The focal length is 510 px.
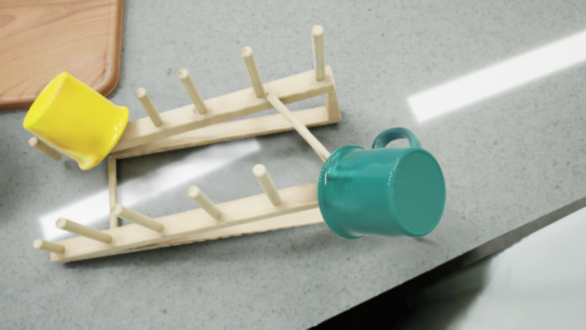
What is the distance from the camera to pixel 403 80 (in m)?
0.57

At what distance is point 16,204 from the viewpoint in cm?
56.5

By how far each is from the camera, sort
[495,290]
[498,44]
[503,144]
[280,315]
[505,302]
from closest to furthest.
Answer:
[505,302] → [495,290] → [280,315] → [503,144] → [498,44]

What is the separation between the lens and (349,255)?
0.52 meters

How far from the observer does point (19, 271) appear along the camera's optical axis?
54.1 centimetres

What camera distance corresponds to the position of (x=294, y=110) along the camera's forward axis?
0.57 meters

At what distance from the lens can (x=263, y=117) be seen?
1.839ft

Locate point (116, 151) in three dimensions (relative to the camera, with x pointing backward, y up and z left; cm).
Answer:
(-56.3, 1.5, 19.6)

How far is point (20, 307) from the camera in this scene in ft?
1.74

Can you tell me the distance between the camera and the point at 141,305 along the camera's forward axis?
520 mm

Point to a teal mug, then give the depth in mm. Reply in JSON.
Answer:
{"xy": [401, 186], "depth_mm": 365}

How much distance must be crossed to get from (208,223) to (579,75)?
16.89 inches

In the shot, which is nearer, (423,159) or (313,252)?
(423,159)

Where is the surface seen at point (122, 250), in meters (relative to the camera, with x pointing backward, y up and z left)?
(-0.527, -0.089, 0.177)

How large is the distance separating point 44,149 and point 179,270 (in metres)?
0.19

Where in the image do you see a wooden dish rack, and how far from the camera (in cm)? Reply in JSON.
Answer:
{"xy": [146, 131], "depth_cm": 51.9}

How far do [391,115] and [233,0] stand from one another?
0.793 ft

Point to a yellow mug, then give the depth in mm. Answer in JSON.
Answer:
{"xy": [92, 127], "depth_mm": 486}

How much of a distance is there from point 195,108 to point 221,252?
15.1 centimetres

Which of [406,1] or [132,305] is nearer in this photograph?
[132,305]
